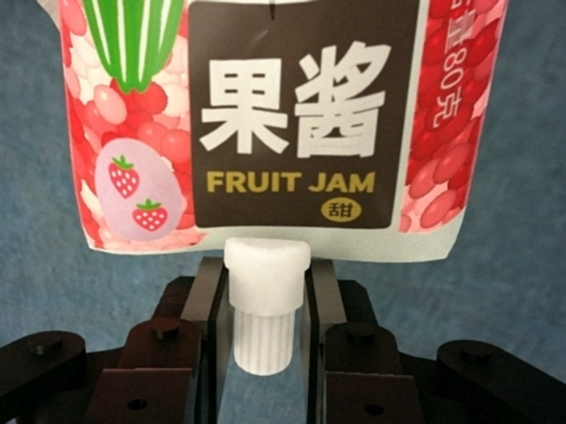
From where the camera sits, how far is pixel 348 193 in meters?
0.135

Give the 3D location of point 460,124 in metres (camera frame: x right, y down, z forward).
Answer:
(0.035, -0.017, 0.135)

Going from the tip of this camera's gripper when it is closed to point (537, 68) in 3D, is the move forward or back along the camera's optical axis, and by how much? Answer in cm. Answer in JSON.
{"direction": "forward", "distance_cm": 9.6}

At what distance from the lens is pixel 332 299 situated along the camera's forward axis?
133 millimetres

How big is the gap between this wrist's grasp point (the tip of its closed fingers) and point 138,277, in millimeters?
200

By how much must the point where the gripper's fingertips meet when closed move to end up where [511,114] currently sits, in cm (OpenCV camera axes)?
(9.1, -5.9, 10.5)

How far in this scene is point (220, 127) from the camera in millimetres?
130

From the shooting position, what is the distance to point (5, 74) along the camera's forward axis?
315 millimetres

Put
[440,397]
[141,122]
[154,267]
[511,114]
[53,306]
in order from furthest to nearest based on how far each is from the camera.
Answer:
[53,306] > [154,267] > [511,114] > [141,122] > [440,397]

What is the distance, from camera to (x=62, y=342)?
0.111 m

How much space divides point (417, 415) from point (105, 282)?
0.286m

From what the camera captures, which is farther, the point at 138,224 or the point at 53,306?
the point at 53,306

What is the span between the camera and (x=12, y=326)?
0.381 m

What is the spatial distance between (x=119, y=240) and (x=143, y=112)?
3.1 centimetres

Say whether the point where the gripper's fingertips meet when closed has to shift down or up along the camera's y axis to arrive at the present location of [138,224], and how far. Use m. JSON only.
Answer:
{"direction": "up", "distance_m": 0.019}

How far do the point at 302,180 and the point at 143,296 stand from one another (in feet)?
0.755

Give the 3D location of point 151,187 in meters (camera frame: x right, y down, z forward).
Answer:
(-0.026, -0.005, 0.136)

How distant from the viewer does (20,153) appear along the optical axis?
1.084 feet

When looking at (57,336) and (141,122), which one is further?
(141,122)

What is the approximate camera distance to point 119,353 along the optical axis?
0.388 ft

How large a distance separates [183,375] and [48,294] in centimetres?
29.4

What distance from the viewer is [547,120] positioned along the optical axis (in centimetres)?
25.7

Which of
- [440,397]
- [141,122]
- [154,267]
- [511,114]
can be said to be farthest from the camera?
[154,267]

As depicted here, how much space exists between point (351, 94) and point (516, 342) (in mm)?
210

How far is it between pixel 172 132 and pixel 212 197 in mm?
15

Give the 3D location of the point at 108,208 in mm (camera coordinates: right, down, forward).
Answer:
(-36, -1, 141)
